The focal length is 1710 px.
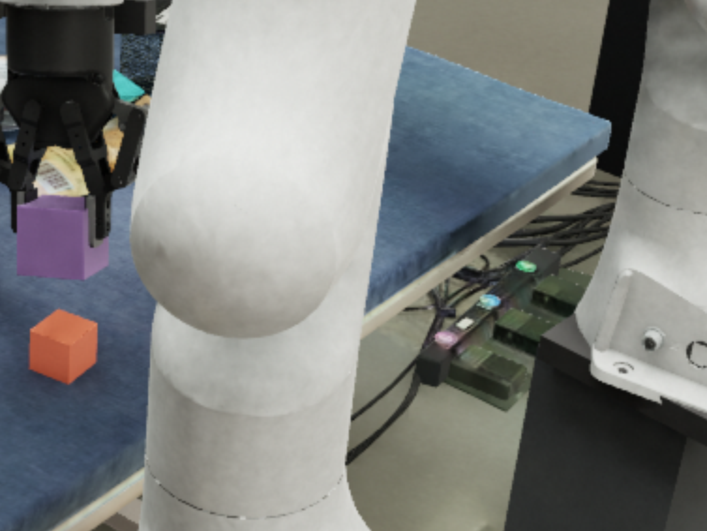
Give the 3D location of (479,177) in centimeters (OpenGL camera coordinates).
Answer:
(11.8, 8.3, -159.4)

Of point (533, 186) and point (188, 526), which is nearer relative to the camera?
point (188, 526)

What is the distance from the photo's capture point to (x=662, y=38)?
124.3 centimetres

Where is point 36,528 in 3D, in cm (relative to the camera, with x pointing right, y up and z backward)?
(-21.0, -17.4, -113.7)

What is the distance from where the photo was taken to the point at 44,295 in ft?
4.416

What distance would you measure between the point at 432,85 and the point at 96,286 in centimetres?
52.9

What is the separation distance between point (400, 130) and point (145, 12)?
47.3cm

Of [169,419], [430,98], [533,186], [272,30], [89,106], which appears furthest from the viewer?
[430,98]

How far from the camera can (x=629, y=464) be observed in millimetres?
1341

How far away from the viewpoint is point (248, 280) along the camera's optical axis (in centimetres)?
73.8

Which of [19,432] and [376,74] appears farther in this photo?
[19,432]

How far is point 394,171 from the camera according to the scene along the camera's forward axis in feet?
5.206

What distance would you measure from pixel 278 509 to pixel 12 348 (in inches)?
17.37

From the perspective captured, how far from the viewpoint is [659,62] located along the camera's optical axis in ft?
4.063

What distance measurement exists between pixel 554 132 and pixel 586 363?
0.434 meters

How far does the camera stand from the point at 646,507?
4.411 feet

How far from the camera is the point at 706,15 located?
3.638 feet
